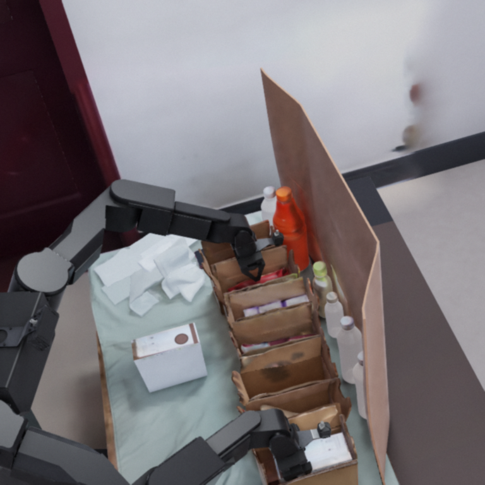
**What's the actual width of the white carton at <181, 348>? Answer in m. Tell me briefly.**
Measured across, the white carton at <181, 348> comes to 0.18 m.

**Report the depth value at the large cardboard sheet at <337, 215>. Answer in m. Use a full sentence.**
The distance between the lens and the large cardboard sheet at <337, 215> is 2.14 m.

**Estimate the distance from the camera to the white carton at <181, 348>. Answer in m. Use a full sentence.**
Measured from the camera, the white carton at <181, 348> is 2.31 m away.

